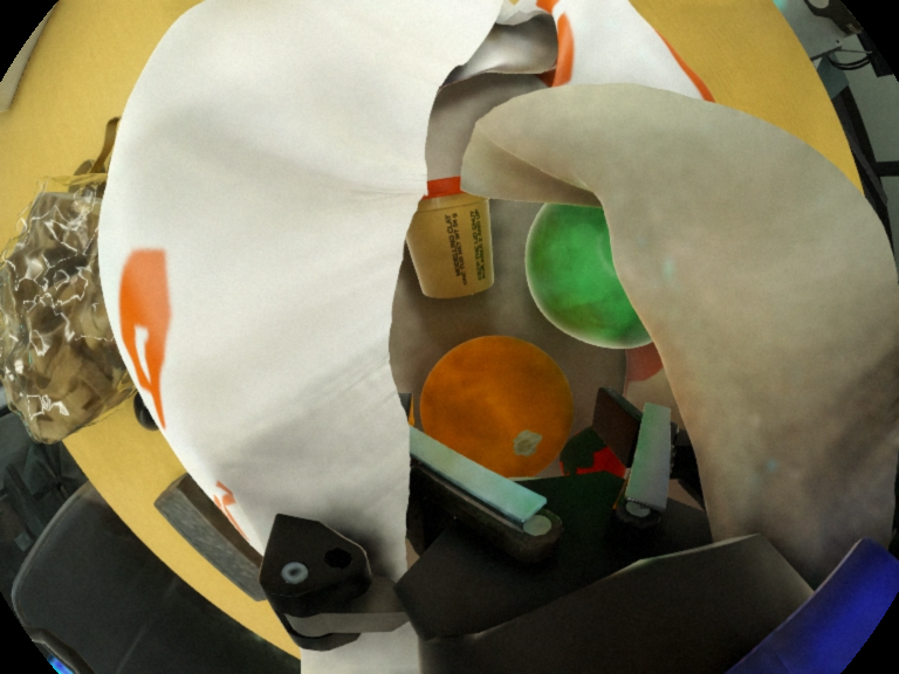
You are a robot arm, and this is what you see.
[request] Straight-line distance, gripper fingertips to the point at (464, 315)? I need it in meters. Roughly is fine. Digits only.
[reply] 0.05
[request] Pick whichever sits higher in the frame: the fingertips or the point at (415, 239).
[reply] The point at (415, 239)
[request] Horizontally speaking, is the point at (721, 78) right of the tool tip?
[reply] Yes
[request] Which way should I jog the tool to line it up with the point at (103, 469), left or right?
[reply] left
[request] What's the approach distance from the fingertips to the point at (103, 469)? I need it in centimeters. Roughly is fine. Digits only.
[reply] 4
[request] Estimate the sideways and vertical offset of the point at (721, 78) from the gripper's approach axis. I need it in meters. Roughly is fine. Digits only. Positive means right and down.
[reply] 0.19, -0.22
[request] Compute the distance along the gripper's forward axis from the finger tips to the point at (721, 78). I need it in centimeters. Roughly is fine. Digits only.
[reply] 5
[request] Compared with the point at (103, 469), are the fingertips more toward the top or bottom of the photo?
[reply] Top
